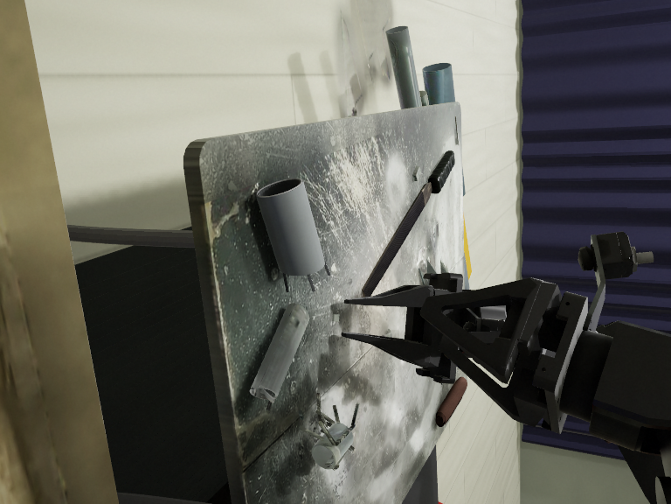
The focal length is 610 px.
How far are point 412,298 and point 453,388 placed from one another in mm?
428

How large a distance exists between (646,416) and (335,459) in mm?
253

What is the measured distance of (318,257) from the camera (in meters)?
0.47

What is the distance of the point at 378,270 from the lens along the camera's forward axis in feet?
2.16

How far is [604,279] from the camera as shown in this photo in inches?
16.21

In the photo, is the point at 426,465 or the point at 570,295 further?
the point at 426,465

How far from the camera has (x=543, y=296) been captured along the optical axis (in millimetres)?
377

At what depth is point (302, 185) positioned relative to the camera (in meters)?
0.44

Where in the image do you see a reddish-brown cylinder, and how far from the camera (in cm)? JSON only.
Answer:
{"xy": [441, 416], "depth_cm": 86.3}

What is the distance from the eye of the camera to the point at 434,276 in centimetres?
60.3

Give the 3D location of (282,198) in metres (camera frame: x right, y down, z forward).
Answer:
(-0.038, -0.038, 0.430)

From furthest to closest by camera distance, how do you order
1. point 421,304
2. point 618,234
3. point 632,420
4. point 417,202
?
point 417,202 > point 421,304 > point 618,234 > point 632,420

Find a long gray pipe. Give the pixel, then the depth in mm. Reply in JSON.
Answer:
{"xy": [404, 74], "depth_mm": 1086}

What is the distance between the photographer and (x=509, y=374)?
37.5 cm

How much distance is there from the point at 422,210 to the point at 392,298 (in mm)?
250

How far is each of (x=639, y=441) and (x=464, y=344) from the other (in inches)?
4.52

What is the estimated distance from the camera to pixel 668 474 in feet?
1.19

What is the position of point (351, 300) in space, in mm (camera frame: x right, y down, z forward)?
(15, 45, 559)

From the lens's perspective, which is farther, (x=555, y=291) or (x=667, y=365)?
(x=555, y=291)
